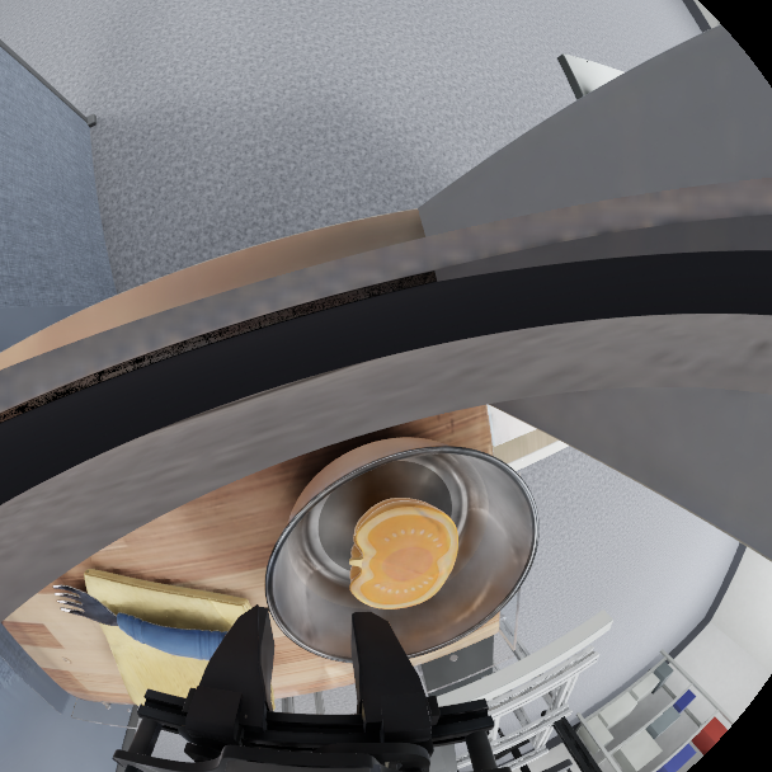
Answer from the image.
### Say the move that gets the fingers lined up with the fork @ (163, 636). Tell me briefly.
The offset is 85 mm left and 54 mm down.

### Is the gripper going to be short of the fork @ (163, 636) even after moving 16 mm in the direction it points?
Yes

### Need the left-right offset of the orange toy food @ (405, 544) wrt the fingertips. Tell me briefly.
About 38 mm right.

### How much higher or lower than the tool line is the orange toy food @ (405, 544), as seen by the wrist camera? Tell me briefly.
You need 17 mm up.

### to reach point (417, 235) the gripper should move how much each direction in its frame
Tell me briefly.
That's 44 mm right, 146 mm up and 68 mm forward.

